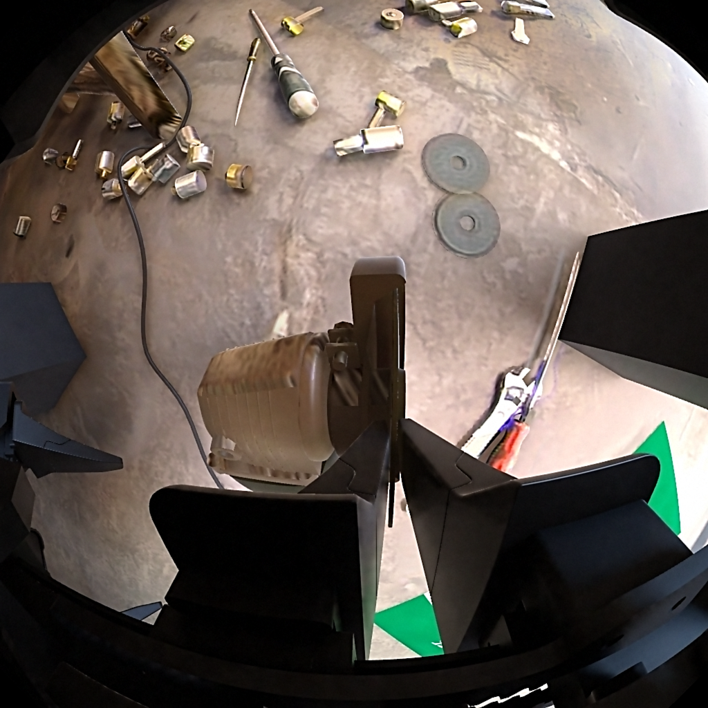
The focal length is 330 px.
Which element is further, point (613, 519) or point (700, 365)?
point (700, 365)

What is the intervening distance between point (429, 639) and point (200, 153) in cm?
79.7

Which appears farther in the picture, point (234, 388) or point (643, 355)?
point (643, 355)

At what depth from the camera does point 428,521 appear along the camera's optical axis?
0.223ft

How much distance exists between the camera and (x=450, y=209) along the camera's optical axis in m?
0.318

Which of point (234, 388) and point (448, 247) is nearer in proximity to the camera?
point (234, 388)

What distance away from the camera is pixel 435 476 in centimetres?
6.2

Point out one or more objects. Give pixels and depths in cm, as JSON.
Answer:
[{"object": "black power cord", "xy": [143, 254], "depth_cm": 31.0}, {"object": "cutting disc", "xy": [488, 234], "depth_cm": 32.0}, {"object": "short brass cylinder", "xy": [245, 174], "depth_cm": 29.5}, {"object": "red handled screwdriver", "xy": [497, 456], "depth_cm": 33.8}]

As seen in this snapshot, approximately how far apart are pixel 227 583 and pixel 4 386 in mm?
203

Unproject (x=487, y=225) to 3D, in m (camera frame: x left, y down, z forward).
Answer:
(-0.147, -0.142, 0.319)

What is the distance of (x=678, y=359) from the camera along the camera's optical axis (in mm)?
154

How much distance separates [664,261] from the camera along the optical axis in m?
0.184

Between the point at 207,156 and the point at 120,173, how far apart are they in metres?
0.115

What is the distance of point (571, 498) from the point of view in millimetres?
33

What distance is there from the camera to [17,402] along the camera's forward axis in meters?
0.115

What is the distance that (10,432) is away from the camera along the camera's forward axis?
0.111 meters

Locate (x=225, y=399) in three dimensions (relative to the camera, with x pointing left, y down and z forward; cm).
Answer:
(5.1, 1.8, 12.2)

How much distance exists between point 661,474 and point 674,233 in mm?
452
